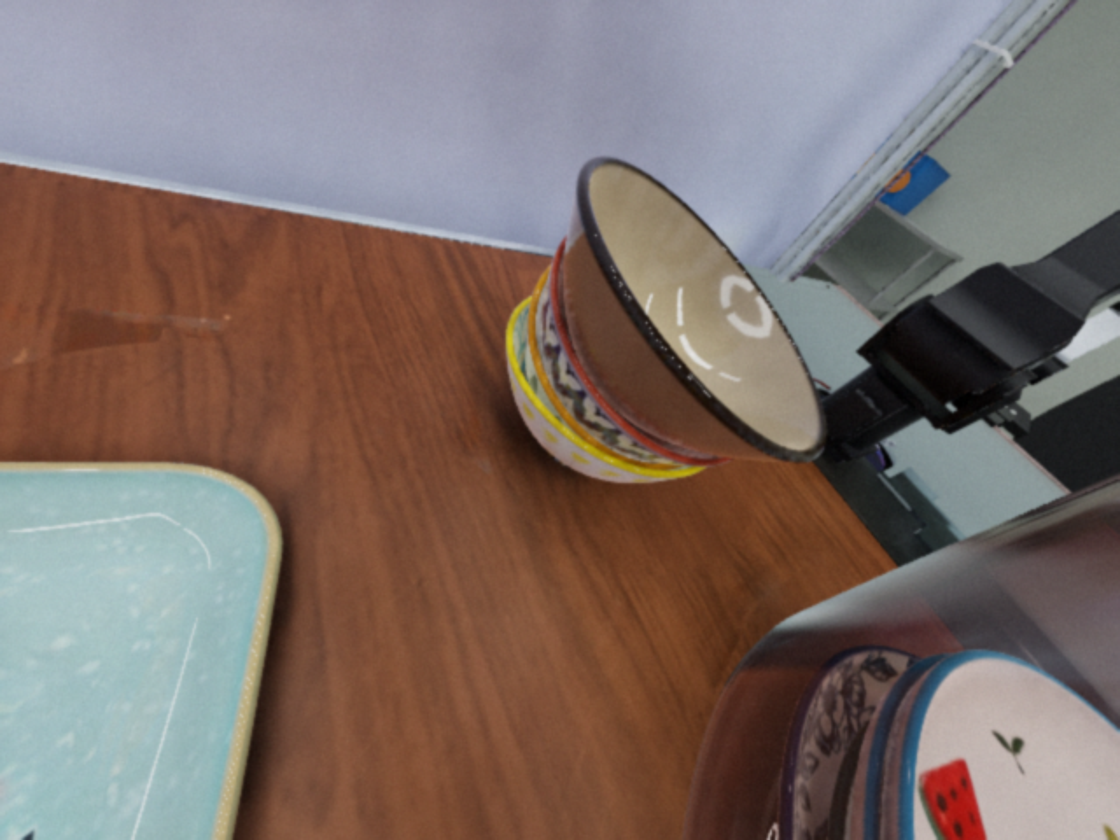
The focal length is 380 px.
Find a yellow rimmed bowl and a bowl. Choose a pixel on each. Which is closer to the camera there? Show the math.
Yellow rimmed bowl: at (573, 448), depth ≈ 15.2 cm
Bowl: at (686, 352), depth ≈ 19.0 cm
Depths: 15.2 < 19.0
Closer to the camera: yellow rimmed bowl
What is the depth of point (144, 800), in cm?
9.1
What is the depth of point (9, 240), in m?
0.166
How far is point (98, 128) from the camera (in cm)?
23.2
